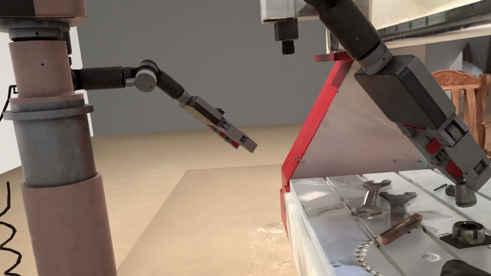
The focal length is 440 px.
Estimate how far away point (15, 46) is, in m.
0.822
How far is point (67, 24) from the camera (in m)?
0.861
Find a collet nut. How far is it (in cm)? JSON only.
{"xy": [469, 227], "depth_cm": 66.4}
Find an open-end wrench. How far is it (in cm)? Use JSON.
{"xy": [371, 188], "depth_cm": 91.7}
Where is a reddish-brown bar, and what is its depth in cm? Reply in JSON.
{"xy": [394, 232], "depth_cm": 66.1}
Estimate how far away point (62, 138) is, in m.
0.856
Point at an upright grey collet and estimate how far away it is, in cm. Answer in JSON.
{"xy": [469, 200], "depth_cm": 74.4}
